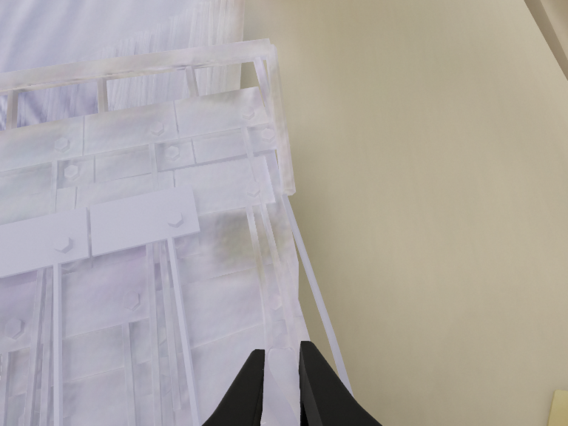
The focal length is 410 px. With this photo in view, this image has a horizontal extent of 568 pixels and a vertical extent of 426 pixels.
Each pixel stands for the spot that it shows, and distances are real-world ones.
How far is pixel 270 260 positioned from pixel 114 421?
0.226ft

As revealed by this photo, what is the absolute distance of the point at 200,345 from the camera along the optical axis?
0.427ft

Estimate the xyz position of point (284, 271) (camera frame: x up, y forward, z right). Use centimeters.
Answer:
(-2.1, 14.4, 0.0)

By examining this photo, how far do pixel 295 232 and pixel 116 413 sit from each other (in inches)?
3.17

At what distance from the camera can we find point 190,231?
14.5 centimetres

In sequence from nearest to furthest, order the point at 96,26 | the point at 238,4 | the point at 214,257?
the point at 214,257, the point at 96,26, the point at 238,4

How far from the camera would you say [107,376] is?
0.423 ft

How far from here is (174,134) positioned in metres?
0.170

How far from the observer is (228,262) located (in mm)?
149

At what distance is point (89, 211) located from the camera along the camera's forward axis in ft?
0.499

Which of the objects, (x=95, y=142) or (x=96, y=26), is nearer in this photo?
(x=95, y=142)

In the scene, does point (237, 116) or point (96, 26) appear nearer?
point (237, 116)

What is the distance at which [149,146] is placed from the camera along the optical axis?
0.549 feet

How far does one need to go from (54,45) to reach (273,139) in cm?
15.9

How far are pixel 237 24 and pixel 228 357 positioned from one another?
229mm

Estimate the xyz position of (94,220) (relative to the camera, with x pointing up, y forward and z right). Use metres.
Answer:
(-0.003, 0.147, -0.068)

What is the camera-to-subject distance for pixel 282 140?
0.169 m

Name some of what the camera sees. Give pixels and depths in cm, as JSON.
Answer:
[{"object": "white rectangular panels", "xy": [159, 212], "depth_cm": 14.9}]
